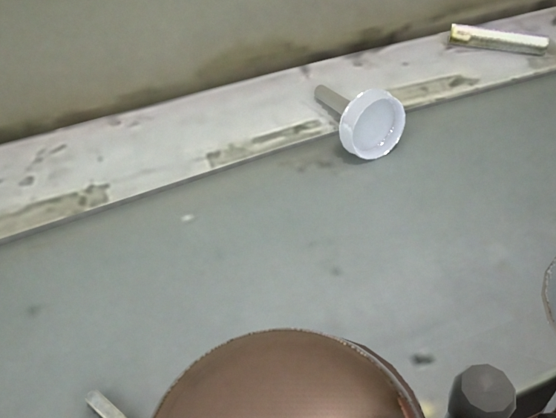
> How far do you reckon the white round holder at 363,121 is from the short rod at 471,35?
18.3 centimeters.
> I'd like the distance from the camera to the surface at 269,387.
10.0 centimeters.
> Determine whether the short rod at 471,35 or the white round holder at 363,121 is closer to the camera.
The white round holder.
